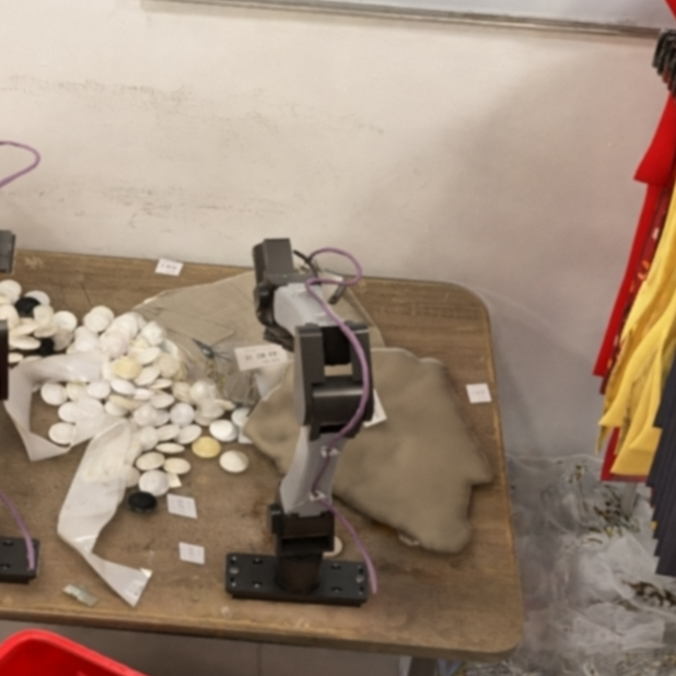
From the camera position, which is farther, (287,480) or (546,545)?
(546,545)

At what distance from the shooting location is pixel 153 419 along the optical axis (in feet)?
9.774

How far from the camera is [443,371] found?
3.157m

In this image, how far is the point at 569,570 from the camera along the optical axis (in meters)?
3.391

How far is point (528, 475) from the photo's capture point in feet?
11.618

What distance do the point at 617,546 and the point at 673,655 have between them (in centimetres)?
36.5

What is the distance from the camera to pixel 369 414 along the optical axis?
8.246ft

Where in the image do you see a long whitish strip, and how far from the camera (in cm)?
[97,474], 289.7 cm

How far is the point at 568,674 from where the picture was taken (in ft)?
10.461

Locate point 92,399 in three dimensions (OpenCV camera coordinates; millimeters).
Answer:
(-369, 93, 2994)

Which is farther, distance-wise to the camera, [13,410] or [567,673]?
[567,673]

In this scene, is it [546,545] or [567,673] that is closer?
[567,673]

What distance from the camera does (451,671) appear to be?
3.235 metres

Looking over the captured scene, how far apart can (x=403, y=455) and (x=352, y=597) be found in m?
0.298

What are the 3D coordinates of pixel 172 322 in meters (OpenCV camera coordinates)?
(-0.261, -0.025, 3.137)

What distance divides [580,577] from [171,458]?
2.694ft

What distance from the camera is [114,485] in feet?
9.425

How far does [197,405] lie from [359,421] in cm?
54.2
